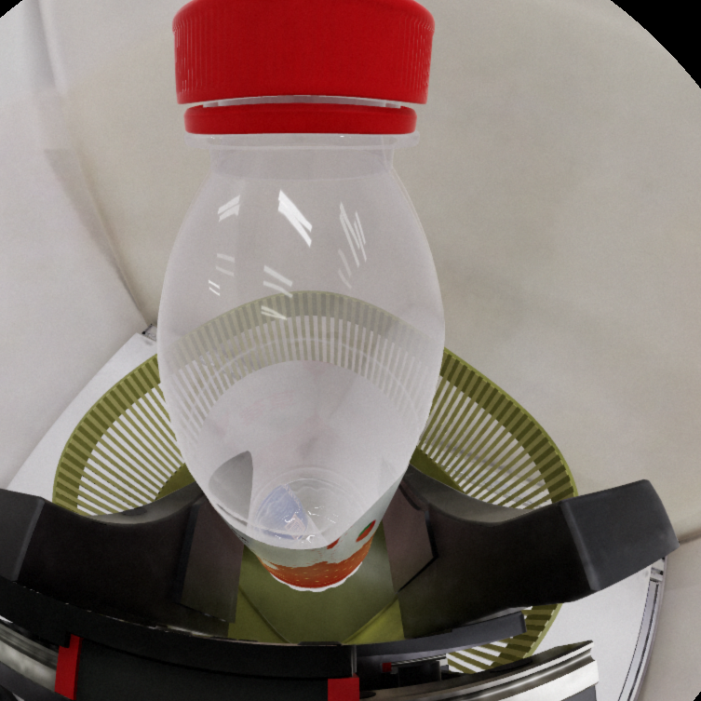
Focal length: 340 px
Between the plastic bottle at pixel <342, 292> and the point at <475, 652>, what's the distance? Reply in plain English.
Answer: Looks like 18.6 cm.
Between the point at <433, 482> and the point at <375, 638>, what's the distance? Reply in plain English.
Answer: Looks like 27.6 cm.
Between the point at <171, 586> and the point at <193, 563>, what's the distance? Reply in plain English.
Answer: Looks like 1.0 cm.
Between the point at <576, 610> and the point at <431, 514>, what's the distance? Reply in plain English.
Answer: Looks like 49.7 cm.
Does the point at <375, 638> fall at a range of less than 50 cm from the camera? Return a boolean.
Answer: true
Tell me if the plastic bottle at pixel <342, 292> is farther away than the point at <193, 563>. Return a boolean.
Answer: false
